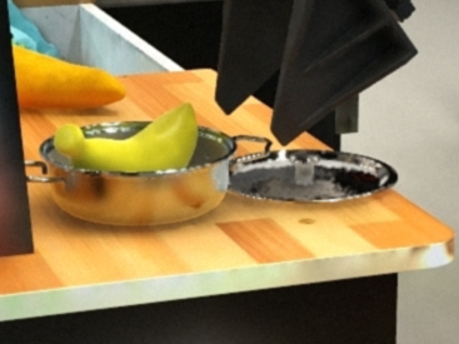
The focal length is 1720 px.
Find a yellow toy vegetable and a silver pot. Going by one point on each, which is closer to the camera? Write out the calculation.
Yellow toy vegetable: at (95, 85), depth ≈ 104.4 cm
Silver pot: at (130, 190), depth ≈ 82.1 cm
Compare the depths: 82.1 < 104.4
Closer to the camera: silver pot
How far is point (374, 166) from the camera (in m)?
0.931
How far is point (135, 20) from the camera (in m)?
2.395
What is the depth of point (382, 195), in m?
0.890
